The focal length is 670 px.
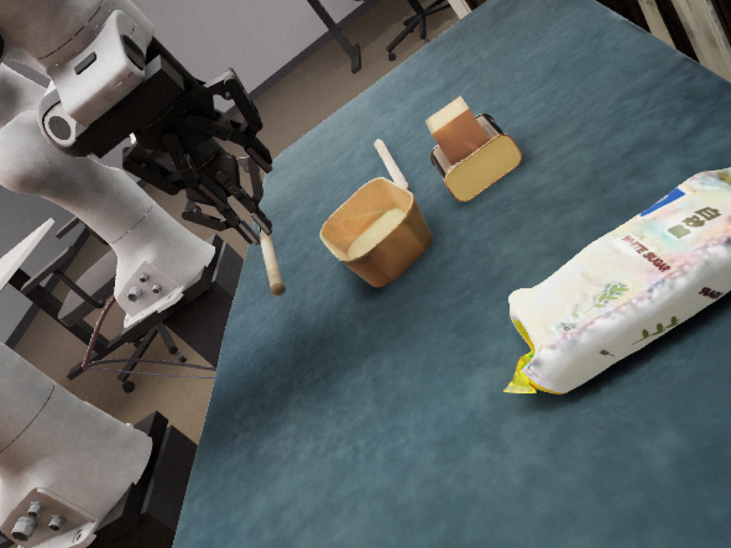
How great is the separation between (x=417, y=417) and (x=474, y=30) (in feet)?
3.014

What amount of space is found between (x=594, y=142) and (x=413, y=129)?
427 millimetres

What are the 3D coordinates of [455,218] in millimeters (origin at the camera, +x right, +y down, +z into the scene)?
(108, -67, 807)

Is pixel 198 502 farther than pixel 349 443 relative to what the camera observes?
Yes

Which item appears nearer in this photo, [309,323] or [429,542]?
[429,542]

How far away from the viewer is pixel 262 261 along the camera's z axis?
111.7 centimetres

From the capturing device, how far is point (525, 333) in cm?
54.7

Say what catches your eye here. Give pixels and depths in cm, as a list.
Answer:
- tan container (358,233): 92.0 cm
- light orange block (453,123): 77.5 cm
- wooden drumstick (267,252): 86.5 cm

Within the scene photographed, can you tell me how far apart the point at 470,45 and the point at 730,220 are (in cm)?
86.7

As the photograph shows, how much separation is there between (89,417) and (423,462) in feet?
1.504

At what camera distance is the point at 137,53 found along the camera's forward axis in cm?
52.5

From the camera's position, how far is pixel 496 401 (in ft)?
1.803

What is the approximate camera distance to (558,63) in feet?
3.060

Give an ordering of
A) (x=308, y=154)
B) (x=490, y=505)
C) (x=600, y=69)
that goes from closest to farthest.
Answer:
(x=490, y=505) → (x=600, y=69) → (x=308, y=154)

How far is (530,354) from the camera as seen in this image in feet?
1.782

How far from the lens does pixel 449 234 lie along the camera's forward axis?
790 millimetres

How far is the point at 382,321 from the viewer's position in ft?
2.459

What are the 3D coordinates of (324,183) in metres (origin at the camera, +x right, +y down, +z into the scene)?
(-0.073, -0.161, 1.200)
